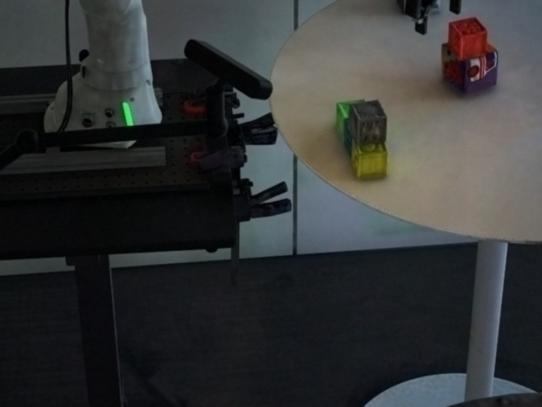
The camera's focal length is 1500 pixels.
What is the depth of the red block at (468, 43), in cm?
285.0
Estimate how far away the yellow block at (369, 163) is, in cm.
273.5
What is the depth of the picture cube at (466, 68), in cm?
278.6
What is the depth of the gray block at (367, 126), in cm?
267.9
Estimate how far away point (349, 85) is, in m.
2.892
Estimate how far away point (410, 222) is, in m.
2.562
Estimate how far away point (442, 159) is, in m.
2.693
